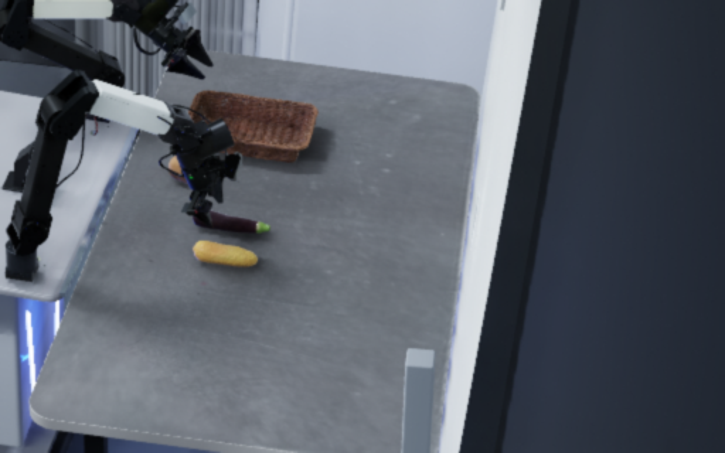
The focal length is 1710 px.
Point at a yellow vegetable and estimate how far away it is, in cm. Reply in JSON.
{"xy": [203, 254], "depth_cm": 354.5}
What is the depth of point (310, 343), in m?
3.39
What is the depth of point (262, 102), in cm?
399.5
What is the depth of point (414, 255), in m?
3.65
